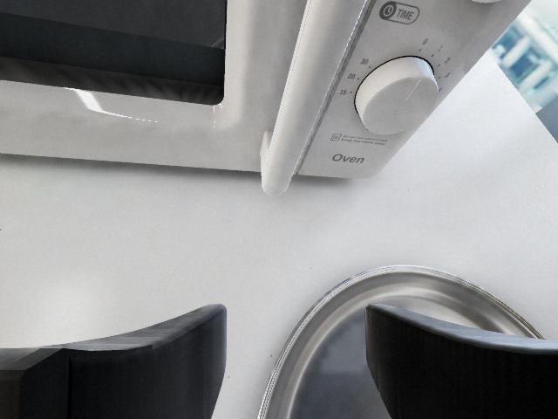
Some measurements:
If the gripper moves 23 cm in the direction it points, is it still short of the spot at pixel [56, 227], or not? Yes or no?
No.
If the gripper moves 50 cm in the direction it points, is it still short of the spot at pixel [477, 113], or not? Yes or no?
No.
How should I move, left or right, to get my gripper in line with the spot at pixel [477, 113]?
right
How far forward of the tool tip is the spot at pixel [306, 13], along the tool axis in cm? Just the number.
0.6
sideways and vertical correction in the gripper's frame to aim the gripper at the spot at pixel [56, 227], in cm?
left by 16.7, up by 3.1
